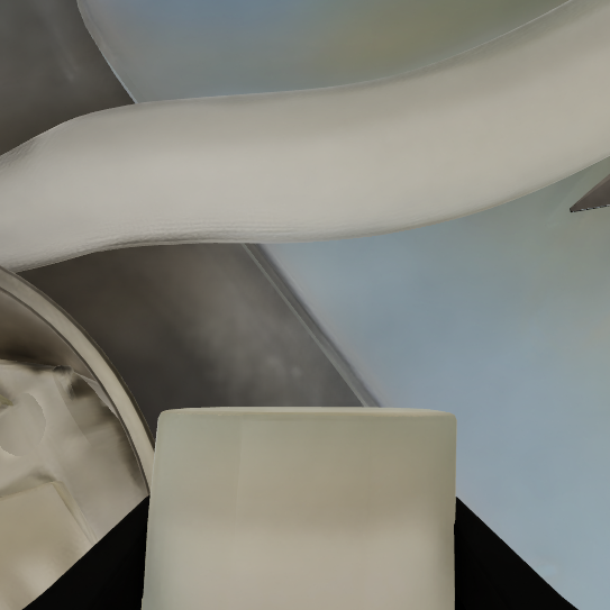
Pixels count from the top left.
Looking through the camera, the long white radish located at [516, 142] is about 6.5 in away.
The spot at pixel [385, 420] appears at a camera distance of 3.4 in.
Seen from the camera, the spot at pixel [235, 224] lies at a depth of 6.7 in.
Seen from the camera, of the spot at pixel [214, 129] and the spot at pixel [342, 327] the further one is the spot at pixel [342, 327].
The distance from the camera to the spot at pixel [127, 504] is 6.7 in.
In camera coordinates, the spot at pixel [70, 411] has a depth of 7.0 in.
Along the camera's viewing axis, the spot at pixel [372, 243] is 8.0 in out.
